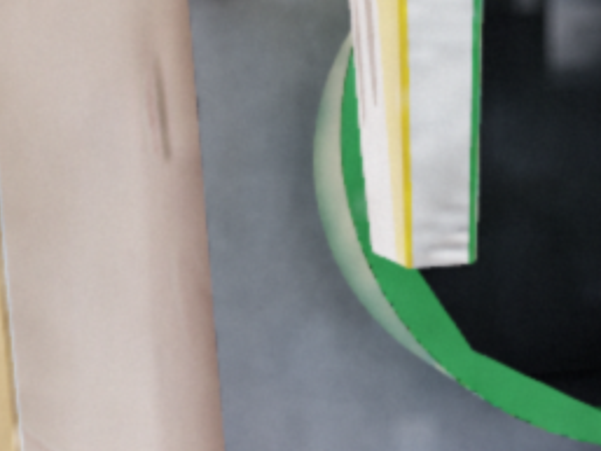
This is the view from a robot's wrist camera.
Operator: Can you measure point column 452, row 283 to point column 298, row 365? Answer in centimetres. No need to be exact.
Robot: 3cm
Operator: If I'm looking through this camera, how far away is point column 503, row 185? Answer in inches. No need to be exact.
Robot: 11in
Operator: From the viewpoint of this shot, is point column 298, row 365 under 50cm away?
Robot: yes
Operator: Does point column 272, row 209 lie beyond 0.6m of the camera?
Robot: no
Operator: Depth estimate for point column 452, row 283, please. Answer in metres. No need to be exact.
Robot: 0.28m
